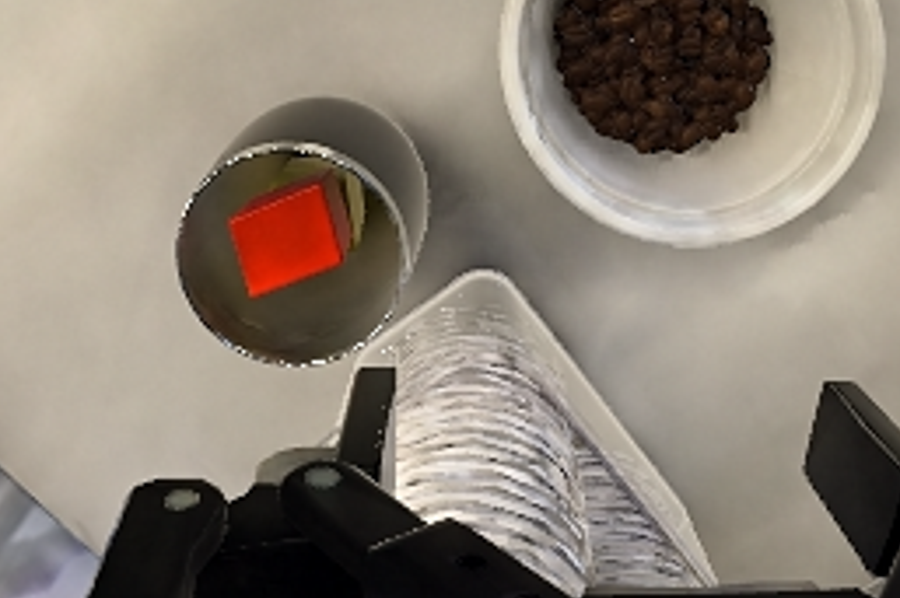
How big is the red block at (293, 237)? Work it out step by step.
Real size ~ 3.2 cm
Edges: (276, 189), (308, 276)
Size in pixels = sqrt((308 - 276)**2 + (276 - 189)**2) = 93 px
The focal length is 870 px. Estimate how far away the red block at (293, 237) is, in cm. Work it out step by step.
Distance = focal length * real size / size in pixels = 870 * 3.2 / 93 = 29.9 cm
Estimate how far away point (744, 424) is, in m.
0.446
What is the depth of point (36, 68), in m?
0.355
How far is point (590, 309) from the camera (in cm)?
41.5
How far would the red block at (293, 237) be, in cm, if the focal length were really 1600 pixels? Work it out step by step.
Distance = focal length * real size / size in pixels = 1600 * 3.2 / 93 = 55.1 cm
